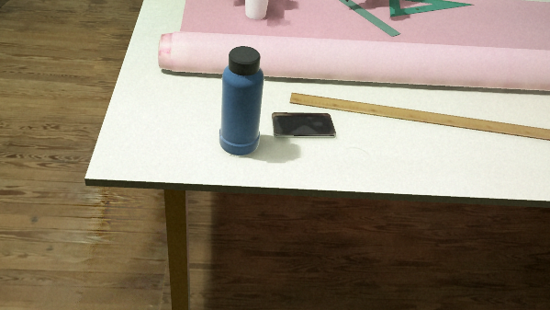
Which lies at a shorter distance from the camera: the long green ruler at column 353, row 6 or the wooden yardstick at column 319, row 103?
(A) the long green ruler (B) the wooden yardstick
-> B
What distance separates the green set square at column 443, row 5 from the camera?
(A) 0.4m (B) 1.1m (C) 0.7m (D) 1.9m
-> D
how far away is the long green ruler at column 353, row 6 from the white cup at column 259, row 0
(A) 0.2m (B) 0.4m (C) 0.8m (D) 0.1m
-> B
